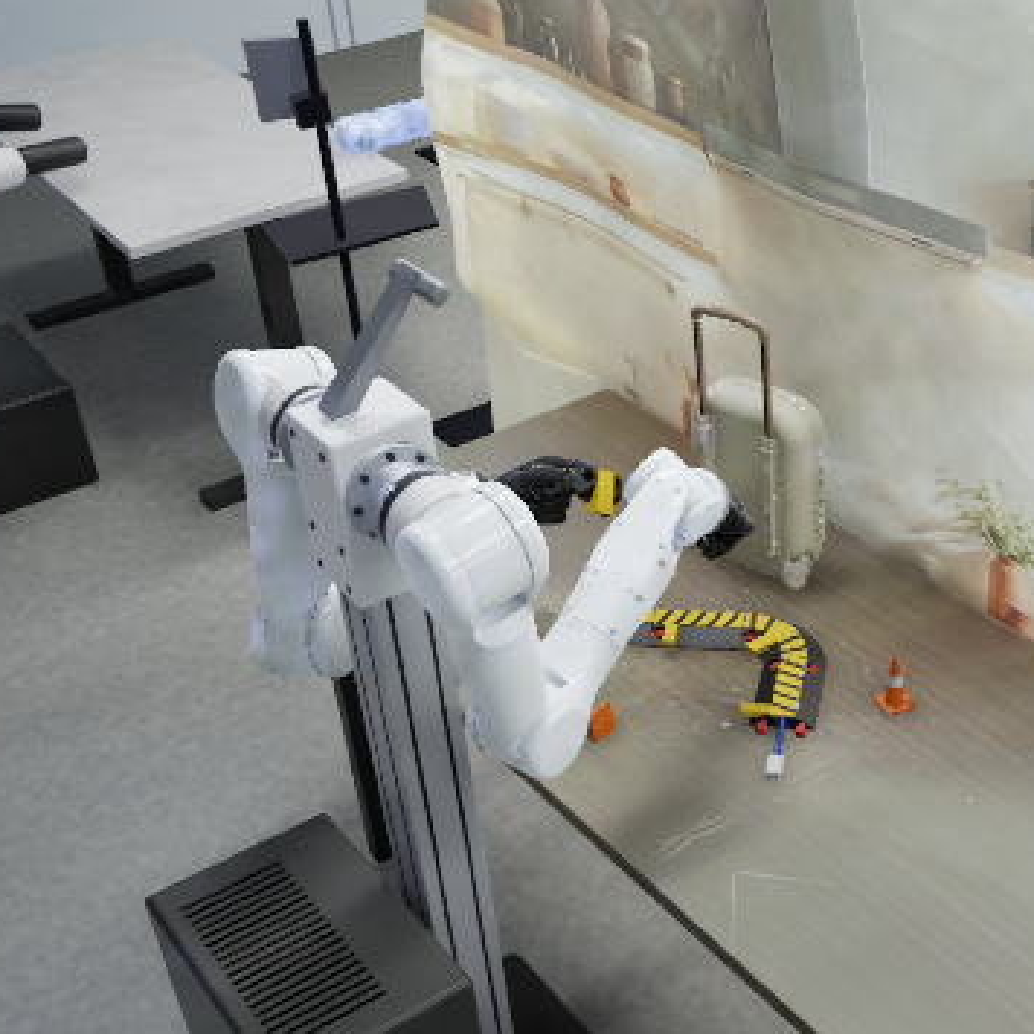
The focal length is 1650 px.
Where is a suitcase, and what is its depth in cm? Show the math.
Position in the image: (782, 501)
Edges: (694, 445), (824, 445)
Size in pixels = 824 - 694 = 130 px
Physical size ~ 19.1 cm
Depth = focal length * physical size / size in pixels = 1650 * 19.1 / 130 = 242.4 cm
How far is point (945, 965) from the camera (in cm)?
183.7
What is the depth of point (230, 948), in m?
2.04
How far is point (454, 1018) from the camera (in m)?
1.99
